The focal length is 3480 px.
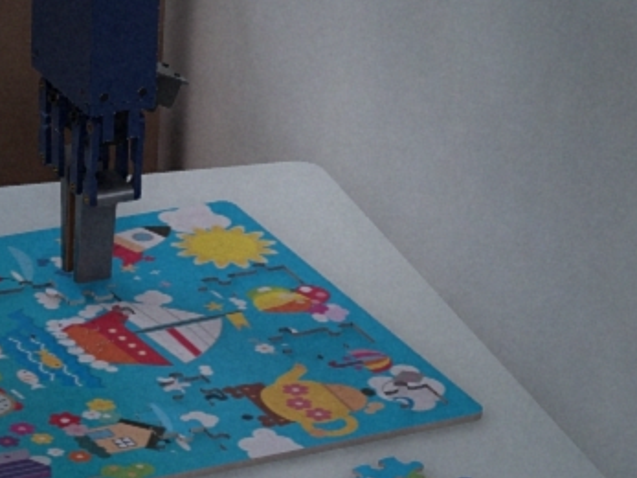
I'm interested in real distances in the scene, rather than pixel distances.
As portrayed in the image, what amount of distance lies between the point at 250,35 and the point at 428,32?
0.307m

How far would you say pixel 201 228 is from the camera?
2065 millimetres

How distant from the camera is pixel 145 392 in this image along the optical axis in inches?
73.46

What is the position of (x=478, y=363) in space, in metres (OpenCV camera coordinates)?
(0.089, 0.069, 1.936)

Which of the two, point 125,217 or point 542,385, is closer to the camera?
point 542,385

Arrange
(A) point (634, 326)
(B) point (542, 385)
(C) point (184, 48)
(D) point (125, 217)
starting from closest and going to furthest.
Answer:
1. (A) point (634, 326)
2. (B) point (542, 385)
3. (D) point (125, 217)
4. (C) point (184, 48)

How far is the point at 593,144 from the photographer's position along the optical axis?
5.906 feet

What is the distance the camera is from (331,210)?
2115mm

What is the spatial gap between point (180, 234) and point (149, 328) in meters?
0.130

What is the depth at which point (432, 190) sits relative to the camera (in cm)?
201.2

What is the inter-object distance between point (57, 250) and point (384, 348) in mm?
216

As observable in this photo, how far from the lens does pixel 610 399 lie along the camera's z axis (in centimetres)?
181.0

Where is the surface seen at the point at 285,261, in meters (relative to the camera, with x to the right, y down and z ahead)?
(-0.019, 0.013, 2.030)

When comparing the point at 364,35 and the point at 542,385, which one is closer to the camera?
the point at 542,385

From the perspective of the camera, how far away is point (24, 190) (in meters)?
2.114

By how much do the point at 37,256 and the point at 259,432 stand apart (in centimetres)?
24.4

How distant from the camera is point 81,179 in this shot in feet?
6.331

